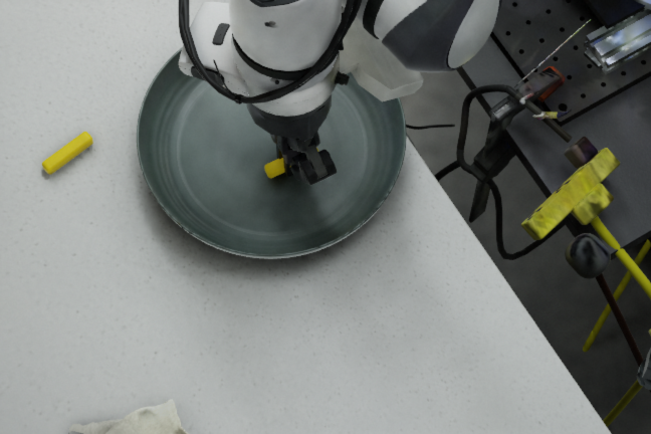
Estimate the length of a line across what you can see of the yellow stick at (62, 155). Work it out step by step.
Physical span ≈ 5.3 cm
Opposite edges: (45, 169), (90, 135)
Span in the image = sqrt((90 - 45)^2 + (169 - 135)^2) = 56 px
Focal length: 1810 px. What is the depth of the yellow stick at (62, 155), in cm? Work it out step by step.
Distance = focal length * physical span / span in the image = 1810 * 5.3 / 56 = 171.3 cm
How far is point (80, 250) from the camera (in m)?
1.65
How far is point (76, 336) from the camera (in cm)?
162.0
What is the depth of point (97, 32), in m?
1.75
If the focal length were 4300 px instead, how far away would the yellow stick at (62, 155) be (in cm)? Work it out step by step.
Distance = focal length * physical span / span in the image = 4300 * 5.3 / 56 = 407.0 cm
